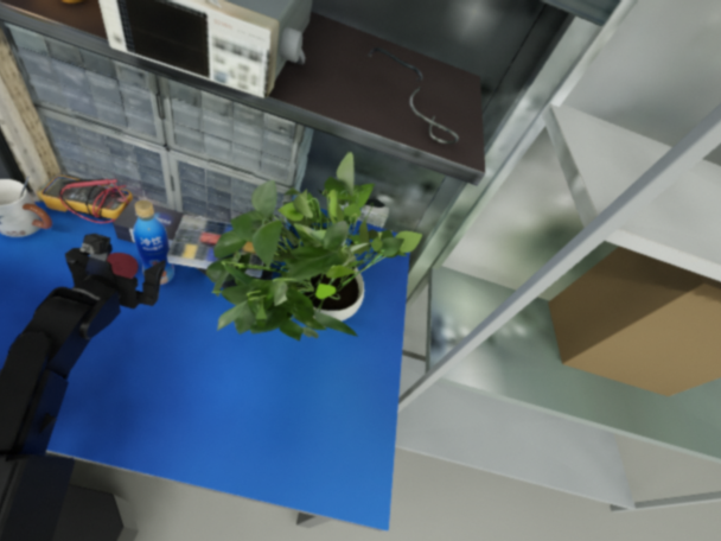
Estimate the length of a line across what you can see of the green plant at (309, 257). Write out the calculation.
Real size: about 31.3 cm
Edges: (243, 214), (363, 293)
Size in pixels = sqrt((363 - 243)^2 + (293 - 214)^2) = 144 px
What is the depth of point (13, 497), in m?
0.391
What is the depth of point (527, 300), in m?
0.617
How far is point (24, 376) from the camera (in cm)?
45.9
